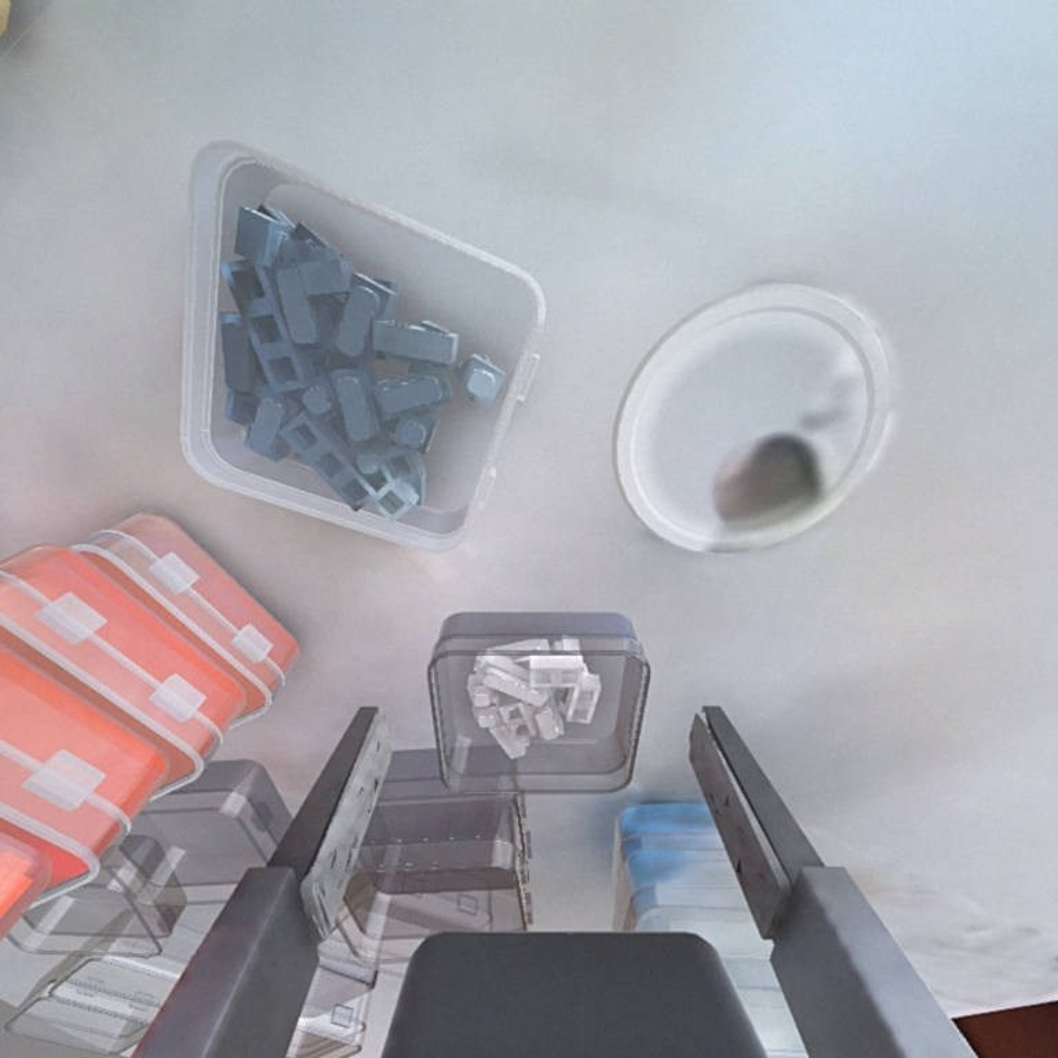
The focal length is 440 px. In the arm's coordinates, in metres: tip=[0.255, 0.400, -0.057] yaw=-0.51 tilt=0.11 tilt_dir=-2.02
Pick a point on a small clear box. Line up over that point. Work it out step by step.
Small clear box: pixel (546, 737)
Spot straight below the gripper: (539, 717)
Gap right in the picture ≈ 0.002 m
Gap up in the picture ≈ -0.008 m
Picture right, in the arm's axes = (cos(yaw), sin(yaw)) = (cos(-0.51), sin(-0.51)) = (0.873, -0.488)
Picture up, in the arm's axes = (-sin(yaw), cos(yaw)) = (0.488, 0.873)
Move = gap right × picture right + gap up × picture up = 0.002 × (0.873, -0.488) + (-0.008) × (0.488, 0.873) = (-0.002, -0.008) m
Goal = tip + move = (0.255, 0.400) + (-0.002, -0.008) = (0.253, 0.392) m
Length of the move = √((-0.002)² + (-0.008)²) = 0.008 m
Already lined up (within 0.02 m)? 0.008 < 0.02, so yes
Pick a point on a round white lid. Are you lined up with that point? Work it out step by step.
Round white lid: pixel (779, 374)
Spot straight below the gripper: (539, 717)
Gap right in the picture ≈ 0.051 m
Gap up in the picture ≈ 0.083 m
Picture right, in the arm's axes = (cos(yaw), sin(yaw)) = (cos(-0.51), sin(-0.51)) = (0.873, -0.488)
Picture up, in the arm's axes = (-sin(yaw), cos(yaw)) = (0.488, 0.873)
Move = gap right × picture right + gap up × picture up = 0.051 × (0.873, -0.488) + 0.083 × (0.488, 0.873) = (0.085, 0.048) m
Goal = tip + move = (0.255, 0.400) + (0.085, 0.048) = (0.340, 0.448) m
Length of the move = √(0.085² + 0.048²) = 0.098 m
Lined up (within 0.02 m)? 0.098 ≥ 0.02, so no
